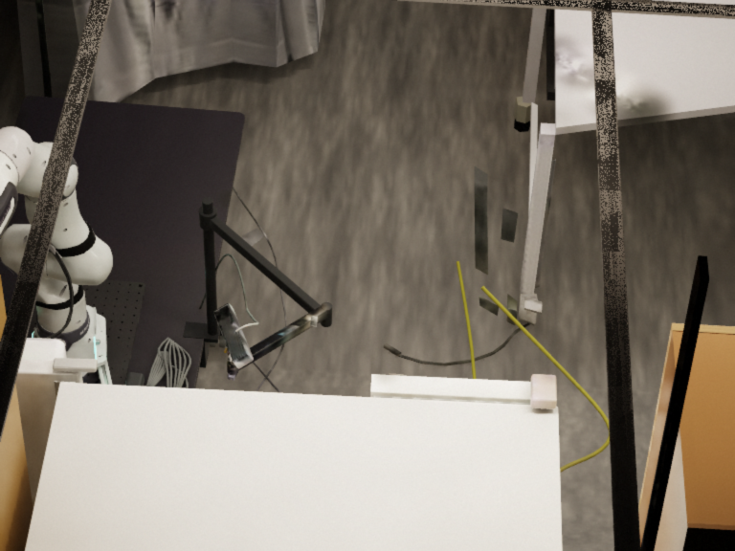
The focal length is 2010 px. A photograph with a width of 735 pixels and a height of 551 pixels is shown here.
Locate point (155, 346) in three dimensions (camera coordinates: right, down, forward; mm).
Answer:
(-502, 169, 4758)

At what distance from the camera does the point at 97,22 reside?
7.910 ft

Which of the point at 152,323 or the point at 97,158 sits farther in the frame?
the point at 97,158

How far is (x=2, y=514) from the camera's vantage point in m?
3.162

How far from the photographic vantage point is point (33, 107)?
17.663 feet

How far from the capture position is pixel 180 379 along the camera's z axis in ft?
15.276

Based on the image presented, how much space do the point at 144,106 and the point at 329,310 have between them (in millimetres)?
1338

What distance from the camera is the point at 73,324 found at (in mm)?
4509

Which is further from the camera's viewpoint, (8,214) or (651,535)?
(8,214)

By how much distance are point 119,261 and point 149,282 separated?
108 mm

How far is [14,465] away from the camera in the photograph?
324.0 centimetres

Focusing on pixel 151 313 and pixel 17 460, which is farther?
pixel 151 313

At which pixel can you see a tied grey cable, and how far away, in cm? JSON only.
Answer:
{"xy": [160, 358], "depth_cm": 471.7}

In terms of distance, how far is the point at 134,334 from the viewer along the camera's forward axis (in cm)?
476.6

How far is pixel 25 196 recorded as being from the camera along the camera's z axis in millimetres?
4270

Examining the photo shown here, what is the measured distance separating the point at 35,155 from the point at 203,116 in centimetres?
132.1

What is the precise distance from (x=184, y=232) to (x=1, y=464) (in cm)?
196.1

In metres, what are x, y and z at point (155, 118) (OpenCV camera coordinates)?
(-0.567, -0.421, 5.371)
